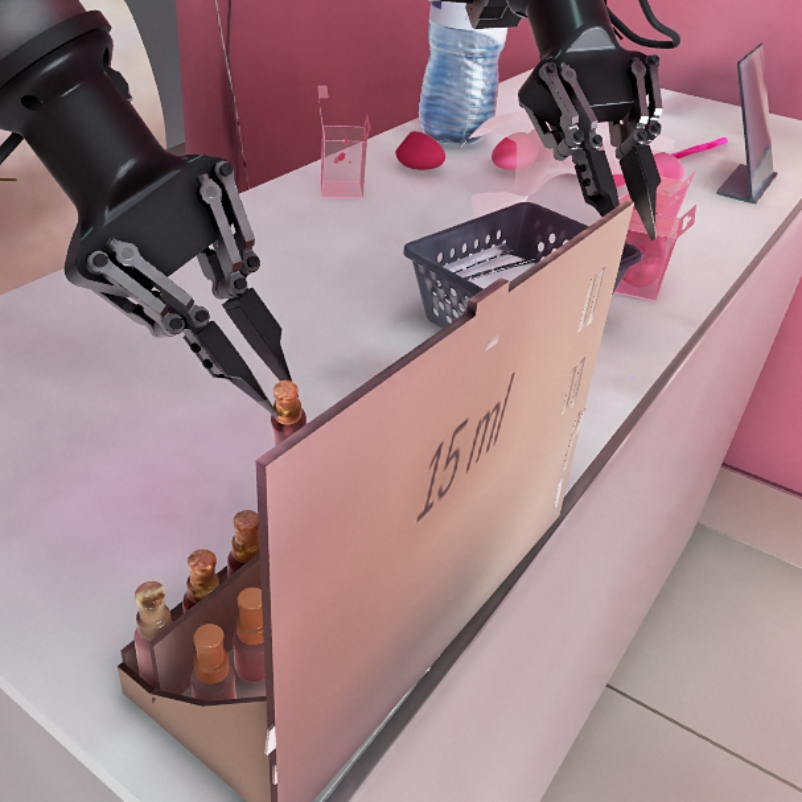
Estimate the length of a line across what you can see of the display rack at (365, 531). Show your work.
Physical span ≈ 29.7 cm
Opposite edges: (185, 746), (627, 233)
Apparent span = sqrt((627 - 185)^2 + (746 - 233)^2) = 677 px
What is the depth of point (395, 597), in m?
0.336
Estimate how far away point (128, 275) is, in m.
0.381
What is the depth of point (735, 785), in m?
1.174
